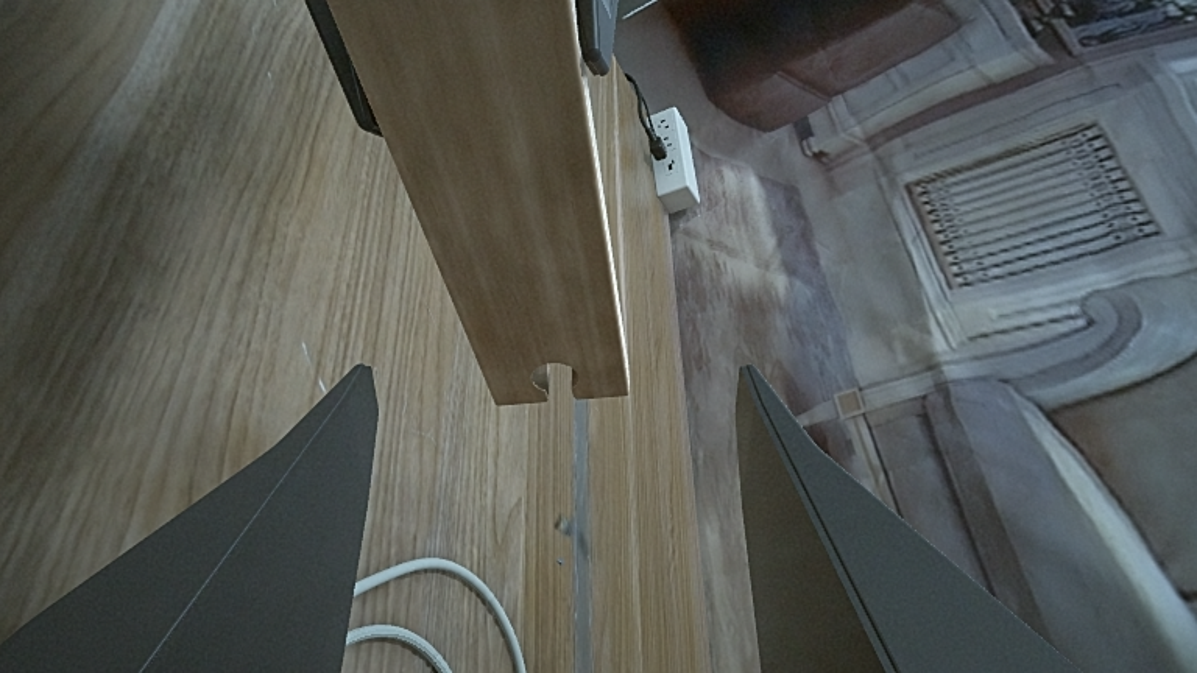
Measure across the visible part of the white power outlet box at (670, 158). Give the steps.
Physical span ~ 14.5 cm
Edges: (662, 110), (680, 210)
Span in the image = sqrt((680 - 662)**2 + (210 - 110)**2) = 102 px
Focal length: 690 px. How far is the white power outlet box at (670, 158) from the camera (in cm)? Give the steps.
Depth = focal length * physical span / span in the image = 690 * 14.5 / 102 = 98.1 cm
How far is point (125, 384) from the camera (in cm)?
22.3
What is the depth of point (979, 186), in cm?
72.3
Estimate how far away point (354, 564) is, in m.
0.128
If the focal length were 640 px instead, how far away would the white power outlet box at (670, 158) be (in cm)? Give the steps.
Depth = focal length * physical span / span in the image = 640 * 14.5 / 102 = 91.0 cm
